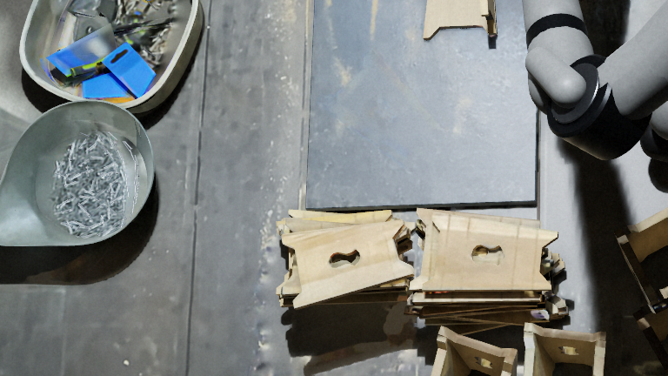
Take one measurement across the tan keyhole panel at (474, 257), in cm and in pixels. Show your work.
Actual size: about 13.0 cm
Edge pixels: (436, 252), (540, 266)
Apparent size = sqrt((540 - 436)^2 + (266 - 252)^2) = 105 px
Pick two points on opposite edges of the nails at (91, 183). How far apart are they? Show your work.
Actual size: about 15.8 cm
Edge pixels: (35, 183), (146, 183)
Apparent size = 146 - 35 = 111 px
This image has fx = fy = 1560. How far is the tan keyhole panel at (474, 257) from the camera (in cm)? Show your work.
Distance from the camera = focal length * actual size / apparent size = 1560 * 13.0 / 105 = 193.1 cm
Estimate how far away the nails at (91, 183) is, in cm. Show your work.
Distance from the camera = focal length * actual size / apparent size = 1560 * 15.8 / 111 = 222.1 cm
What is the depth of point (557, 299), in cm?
200.1
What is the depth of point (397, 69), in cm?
215.3
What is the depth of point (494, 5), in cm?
213.2
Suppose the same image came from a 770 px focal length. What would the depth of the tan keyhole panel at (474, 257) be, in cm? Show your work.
Distance from the camera = focal length * actual size / apparent size = 770 * 13.0 / 105 = 95.3 cm
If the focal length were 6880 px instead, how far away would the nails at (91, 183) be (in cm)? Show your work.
Distance from the camera = focal length * actual size / apparent size = 6880 * 15.8 / 111 = 979.3 cm
